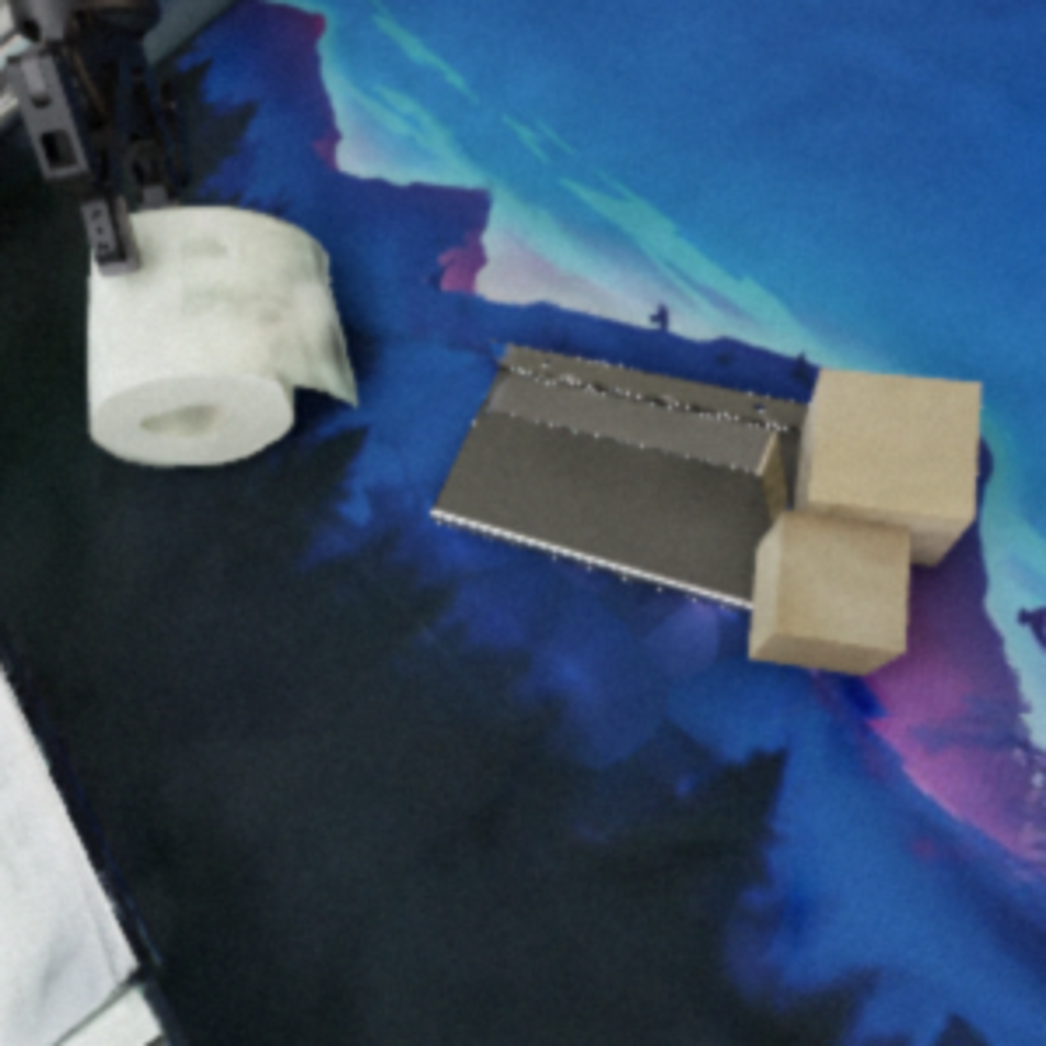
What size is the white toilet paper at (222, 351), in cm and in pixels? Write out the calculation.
Actual size ~ 14.0 cm
Opposite edges: (222, 206), (222, 461)
Apparent size = 461 - 206 = 255 px
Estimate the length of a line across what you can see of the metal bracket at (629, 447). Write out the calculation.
Actual size ~ 10.0 cm
Opposite edges: (593, 570), (652, 374)
Apparent size = sqrt((652 - 593)**2 + (570 - 374)**2) = 205 px
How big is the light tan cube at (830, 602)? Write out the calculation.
Actual size ~ 6.3 cm
Opposite edges: (825, 667), (837, 517)
Apparent size = sqrt((837 - 825)**2 + (667 - 517)**2) = 150 px
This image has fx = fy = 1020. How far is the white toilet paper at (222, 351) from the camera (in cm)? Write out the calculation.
Depth = focal length * actual size / apparent size = 1020 * 14.0 / 255 = 56.0 cm
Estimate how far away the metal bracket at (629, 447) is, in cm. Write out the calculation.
Depth = focal length * actual size / apparent size = 1020 * 10.0 / 205 = 49.8 cm
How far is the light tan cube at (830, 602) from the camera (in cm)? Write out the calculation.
Depth = focal length * actual size / apparent size = 1020 * 6.3 / 150 = 42.8 cm
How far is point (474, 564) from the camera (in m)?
0.52
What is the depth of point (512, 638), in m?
0.50
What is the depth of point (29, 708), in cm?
58.3
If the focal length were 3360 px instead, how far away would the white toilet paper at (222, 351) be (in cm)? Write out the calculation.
Depth = focal length * actual size / apparent size = 3360 * 14.0 / 255 = 184.5 cm
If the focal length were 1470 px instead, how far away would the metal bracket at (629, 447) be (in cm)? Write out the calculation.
Depth = focal length * actual size / apparent size = 1470 * 10.0 / 205 = 71.7 cm
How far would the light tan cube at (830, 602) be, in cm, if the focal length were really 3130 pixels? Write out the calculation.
Depth = focal length * actual size / apparent size = 3130 * 6.3 / 150 = 131.5 cm
